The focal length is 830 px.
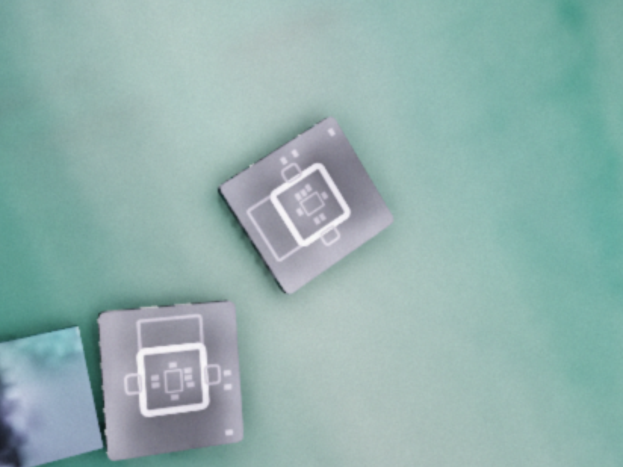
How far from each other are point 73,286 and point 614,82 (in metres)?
0.18

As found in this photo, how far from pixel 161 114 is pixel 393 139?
0.07m

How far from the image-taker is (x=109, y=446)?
0.720ft

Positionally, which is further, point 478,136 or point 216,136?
point 478,136

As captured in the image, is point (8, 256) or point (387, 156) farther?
point (387, 156)

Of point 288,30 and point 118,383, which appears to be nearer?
point 118,383

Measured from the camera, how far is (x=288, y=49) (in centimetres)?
24.0

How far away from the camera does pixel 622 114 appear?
276 mm

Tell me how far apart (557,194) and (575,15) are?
5.9 centimetres

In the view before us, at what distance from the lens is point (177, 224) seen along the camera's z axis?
0.23 metres

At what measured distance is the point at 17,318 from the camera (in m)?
0.22

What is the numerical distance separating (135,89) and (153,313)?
0.06m

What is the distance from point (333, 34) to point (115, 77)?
6.4 cm

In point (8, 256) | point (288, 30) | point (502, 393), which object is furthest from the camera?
point (502, 393)

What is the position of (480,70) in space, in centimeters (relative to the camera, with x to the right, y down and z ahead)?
(5.3, -5.1, 25.9)

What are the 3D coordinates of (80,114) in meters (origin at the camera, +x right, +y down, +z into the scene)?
(-0.060, -0.031, 0.223)

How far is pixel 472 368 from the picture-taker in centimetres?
25.8

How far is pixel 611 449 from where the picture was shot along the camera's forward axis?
274 mm

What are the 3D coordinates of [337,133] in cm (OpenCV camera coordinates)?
(0.8, -2.8, 23.8)

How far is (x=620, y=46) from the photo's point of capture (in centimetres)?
27.5

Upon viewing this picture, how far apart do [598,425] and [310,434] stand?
0.330ft

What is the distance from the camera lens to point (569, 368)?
10.59 inches

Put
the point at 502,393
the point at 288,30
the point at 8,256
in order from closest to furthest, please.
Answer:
the point at 8,256 → the point at 288,30 → the point at 502,393
